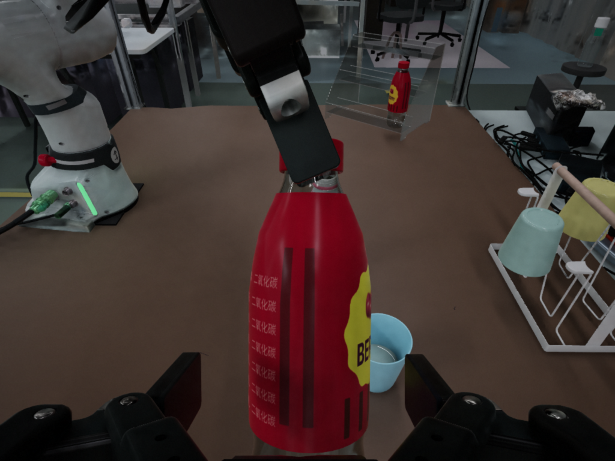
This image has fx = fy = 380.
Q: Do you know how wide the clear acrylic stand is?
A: Approx. 31.6 cm.
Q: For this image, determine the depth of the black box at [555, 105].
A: Approx. 102.9 cm.
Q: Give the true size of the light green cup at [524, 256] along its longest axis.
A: Approx. 10.3 cm.
